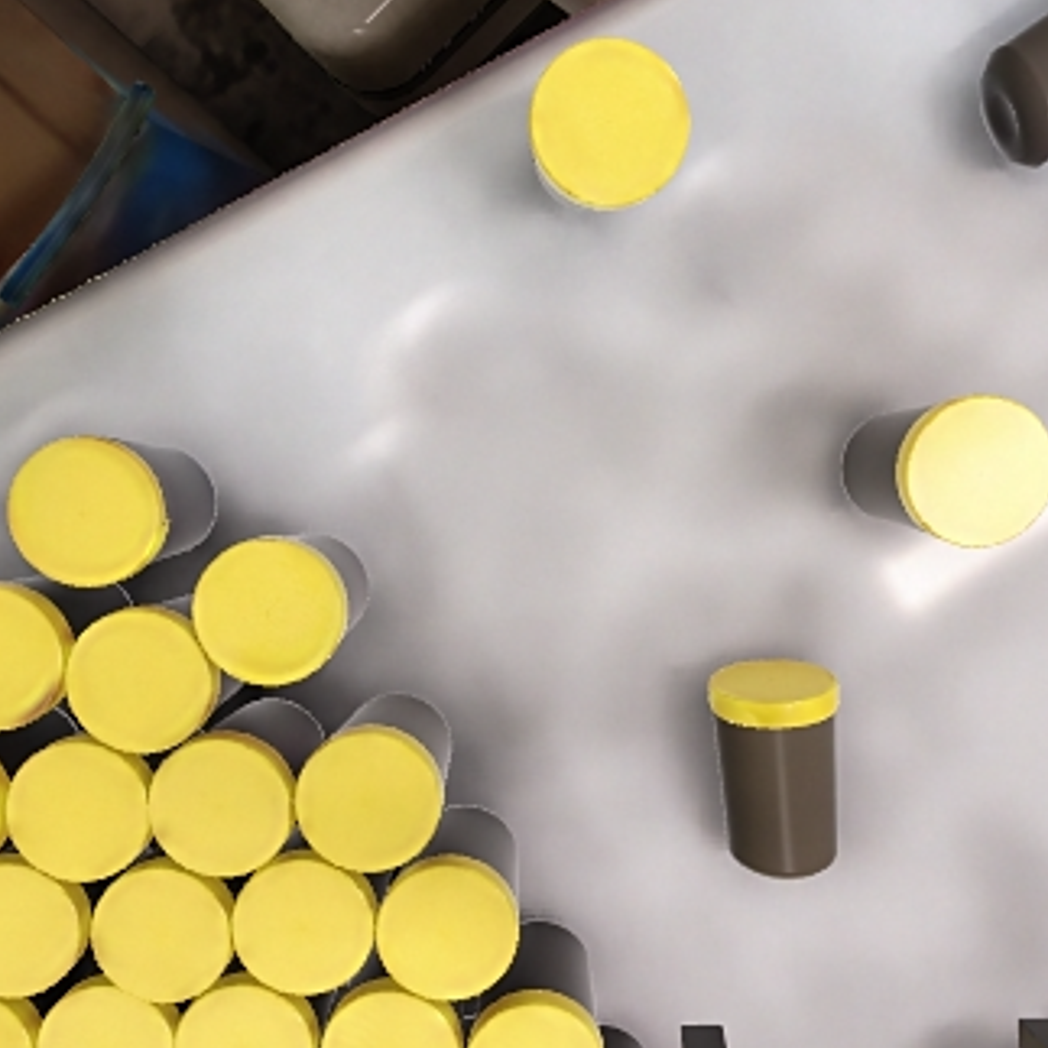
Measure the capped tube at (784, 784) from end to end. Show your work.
Actual span ≈ 5.5 cm
Edges: (769, 658), (796, 878)
Span in pixels = √((796 - 769)² + (878 - 658)²) = 222 px
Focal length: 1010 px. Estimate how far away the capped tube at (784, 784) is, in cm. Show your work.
Distance from the camera = focal length · actual span / span in pixels = 1010 · 5.5 / 222 = 25.0 cm
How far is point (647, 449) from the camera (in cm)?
26.1
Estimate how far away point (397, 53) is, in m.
0.71
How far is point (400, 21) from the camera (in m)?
0.68
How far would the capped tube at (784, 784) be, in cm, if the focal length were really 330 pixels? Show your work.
Distance from the camera = focal length · actual span / span in pixels = 330 · 5.5 / 222 = 8.2 cm
